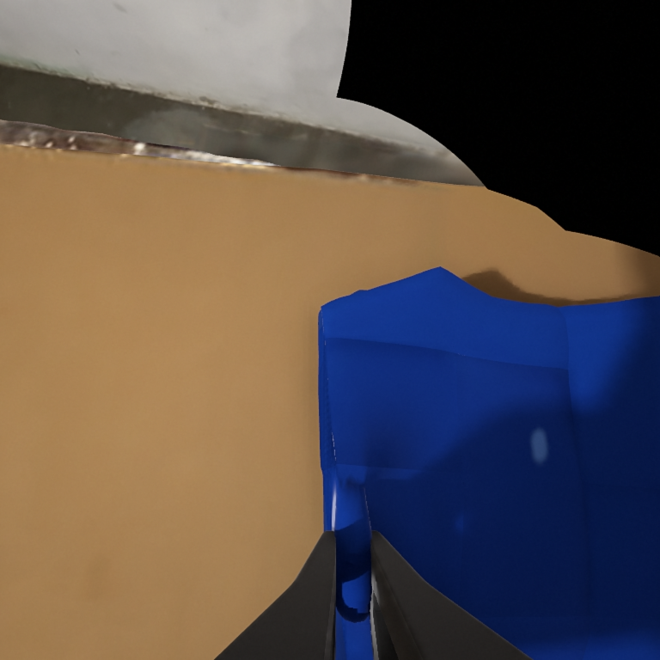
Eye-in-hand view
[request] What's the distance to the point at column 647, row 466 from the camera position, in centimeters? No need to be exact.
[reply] ~14 centimeters.
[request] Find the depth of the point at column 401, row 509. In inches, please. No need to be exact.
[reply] ~5 inches.
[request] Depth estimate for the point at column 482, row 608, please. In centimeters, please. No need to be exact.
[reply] ~13 centimeters.
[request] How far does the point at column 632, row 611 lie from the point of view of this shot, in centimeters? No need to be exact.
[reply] ~13 centimeters.
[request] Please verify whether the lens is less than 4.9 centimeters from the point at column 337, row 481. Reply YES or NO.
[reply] NO.
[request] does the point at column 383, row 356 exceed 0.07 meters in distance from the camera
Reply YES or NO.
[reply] YES.
